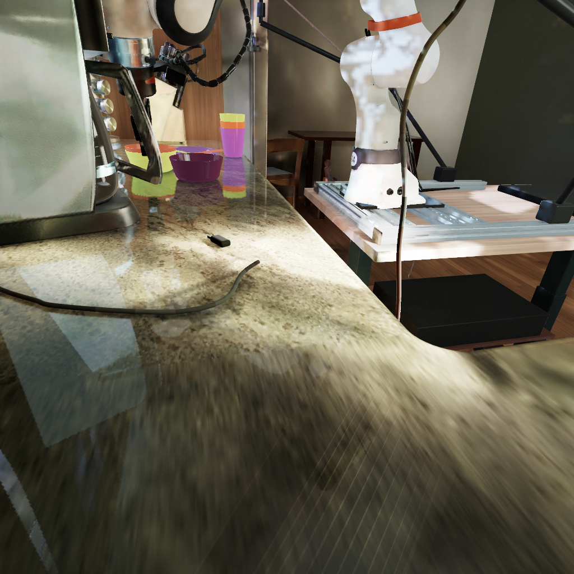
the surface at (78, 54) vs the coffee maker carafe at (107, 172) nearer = the surface at (78, 54)
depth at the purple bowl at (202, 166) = 31.2 inches
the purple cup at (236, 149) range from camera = 44.4 inches
